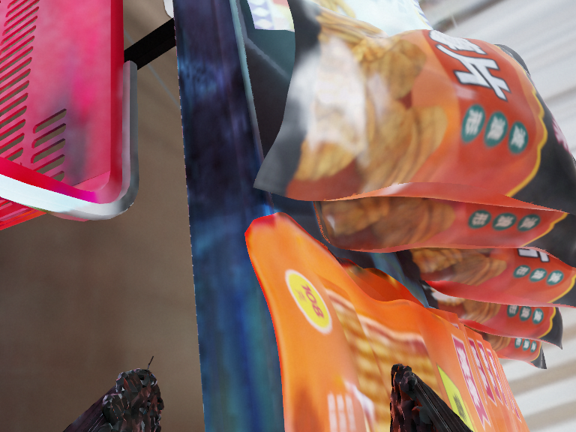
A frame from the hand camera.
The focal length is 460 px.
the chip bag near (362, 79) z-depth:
7 inches
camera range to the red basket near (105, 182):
10 inches
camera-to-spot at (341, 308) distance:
7 inches
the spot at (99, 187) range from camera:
10 inches
